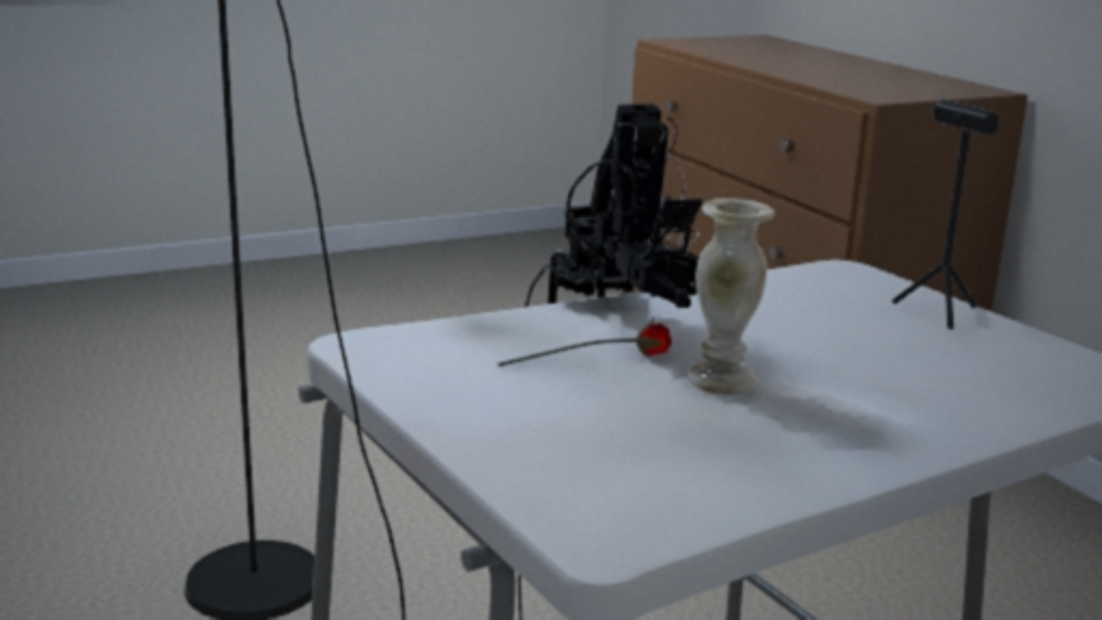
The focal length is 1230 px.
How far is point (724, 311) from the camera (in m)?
1.286
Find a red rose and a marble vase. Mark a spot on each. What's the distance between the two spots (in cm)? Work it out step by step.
Red rose: pixel (648, 345), depth ≈ 139.7 cm
Marble vase: pixel (722, 306), depth ≈ 128.3 cm
Difference across the image ≈ 8.0 cm
Depth difference = 139.7 - 128.3 = 11.4 cm
Distance = √(difference across the image² + depth difference²) = √(8.0² + 11.4²) = 13.9 cm
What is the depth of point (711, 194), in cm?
315.6
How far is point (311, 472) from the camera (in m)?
2.768
